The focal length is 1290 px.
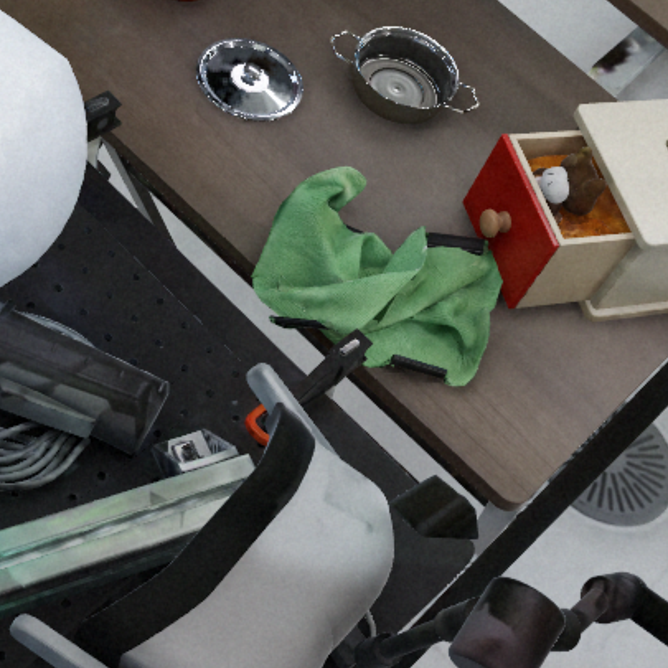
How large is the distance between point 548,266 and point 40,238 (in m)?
0.665

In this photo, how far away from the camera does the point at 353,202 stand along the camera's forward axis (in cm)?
112.1

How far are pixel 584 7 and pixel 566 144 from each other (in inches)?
59.66

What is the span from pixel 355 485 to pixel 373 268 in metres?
0.387

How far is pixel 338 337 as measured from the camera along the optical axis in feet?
3.376

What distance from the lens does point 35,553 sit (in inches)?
29.50

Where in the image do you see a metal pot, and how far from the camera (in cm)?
[404,78], 122.2 cm

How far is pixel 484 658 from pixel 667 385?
0.724 meters

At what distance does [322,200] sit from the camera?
1043 mm

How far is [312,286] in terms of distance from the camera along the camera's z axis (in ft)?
3.426

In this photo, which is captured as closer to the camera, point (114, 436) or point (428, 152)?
point (114, 436)

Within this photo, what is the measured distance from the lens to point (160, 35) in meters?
1.164

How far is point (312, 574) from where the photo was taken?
26.39 inches

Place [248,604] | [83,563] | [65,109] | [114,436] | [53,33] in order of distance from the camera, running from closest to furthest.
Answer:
1. [65,109]
2. [248,604]
3. [83,563]
4. [114,436]
5. [53,33]

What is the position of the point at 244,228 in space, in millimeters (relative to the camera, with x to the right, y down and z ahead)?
(-74, -87, 1070)

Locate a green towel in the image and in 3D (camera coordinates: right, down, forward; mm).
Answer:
[398,310], at (52, -18, 1050)

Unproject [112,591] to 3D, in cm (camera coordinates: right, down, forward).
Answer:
(-13.6, 15.8, 78.1)

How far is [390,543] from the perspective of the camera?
0.708m

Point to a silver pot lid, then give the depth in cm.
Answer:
(246,68), 115.2 cm

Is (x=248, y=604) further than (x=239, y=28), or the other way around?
(x=239, y=28)
